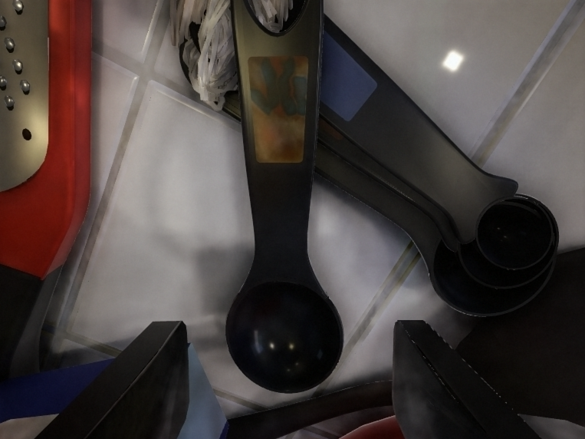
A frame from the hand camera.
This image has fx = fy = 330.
Operator: depth from camera for the black measuring spoons at 296,80
Answer in millimetres.
Robot: The depth is 88 millimetres.
Operator: Please report the distance between the lens and point 333,354. Answer in millimetres.
Robot: 119 millimetres.
Operator: Looking at this photo, what's the depth of point 340,304? Answer in millimetres.
Robot: Maybe 131 millimetres.
Operator: Is point 313,31 more than 180 millimetres from where the picture was taken?
Robot: no
Operator: Verify: point 417,118 has smaller depth from the camera than point 202,198.
Robot: yes
Operator: I'd like the distance from the camera to point 366,29. Answer in millimetres.
Robot: It's roughly 101 millimetres from the lens.
Operator: depth from camera for point 119,250
Answer in millimetres.
Robot: 124 millimetres from the camera.
